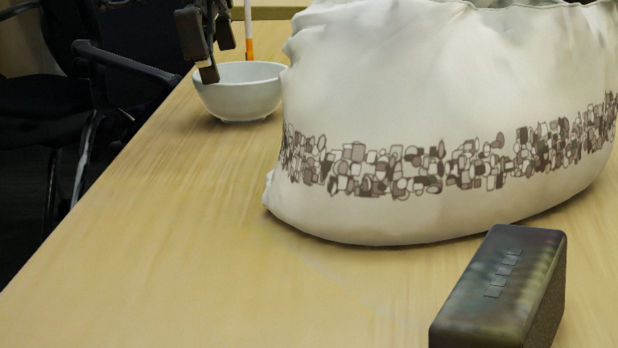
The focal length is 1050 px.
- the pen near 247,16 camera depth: 163 centimetres
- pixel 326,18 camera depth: 99 centimetres
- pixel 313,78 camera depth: 98 centimetres
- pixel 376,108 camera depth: 93 centimetres
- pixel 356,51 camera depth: 96 centimetres
